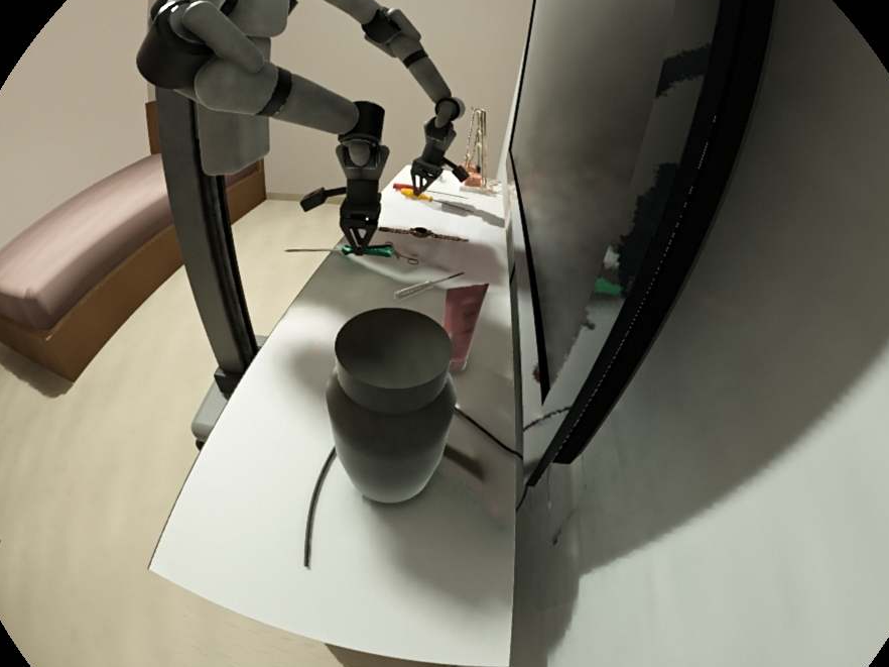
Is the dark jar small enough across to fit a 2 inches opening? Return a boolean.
false
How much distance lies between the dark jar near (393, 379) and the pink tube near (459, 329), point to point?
8.6 inches
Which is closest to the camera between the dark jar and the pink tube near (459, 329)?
the dark jar
